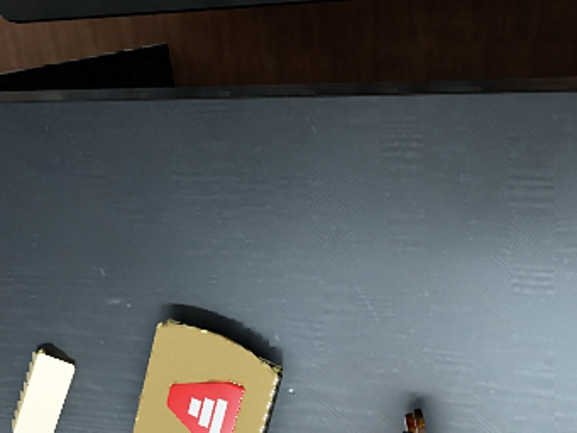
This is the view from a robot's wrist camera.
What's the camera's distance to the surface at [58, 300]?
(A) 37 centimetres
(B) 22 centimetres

(B) 22 centimetres

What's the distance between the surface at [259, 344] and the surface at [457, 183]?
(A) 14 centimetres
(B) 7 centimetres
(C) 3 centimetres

(B) 7 centimetres

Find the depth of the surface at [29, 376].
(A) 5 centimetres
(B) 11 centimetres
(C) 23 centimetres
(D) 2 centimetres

(C) 23 centimetres

